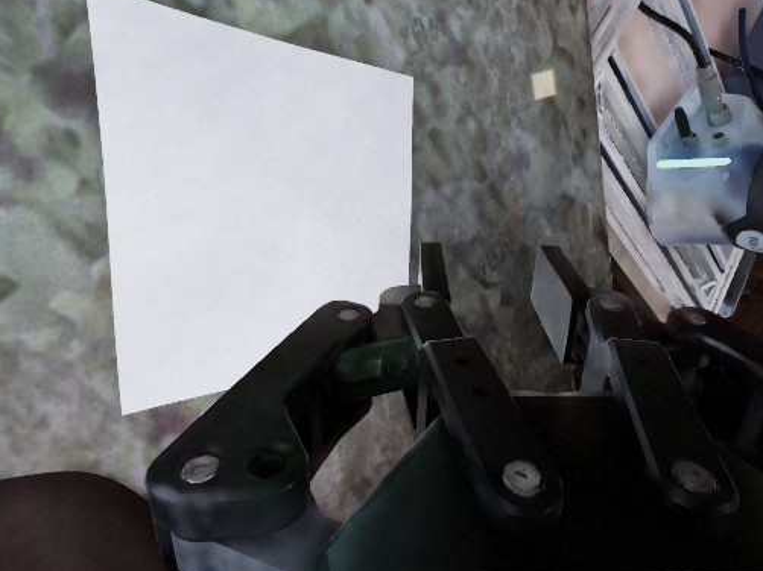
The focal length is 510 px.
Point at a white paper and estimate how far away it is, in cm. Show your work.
Position in the image: (245, 141)
Edges: (106, 198), (411, 172)
Apparent size = sqrt((411 - 106)^2 + (198 - 172)^2) = 306 px
True size: about 14.9 cm
Distance from the camera = focal length * true size / apparent size = 510 * 14.9 / 306 = 24.8 cm
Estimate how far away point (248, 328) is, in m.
0.243
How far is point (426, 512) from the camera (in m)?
0.074
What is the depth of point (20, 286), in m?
0.191
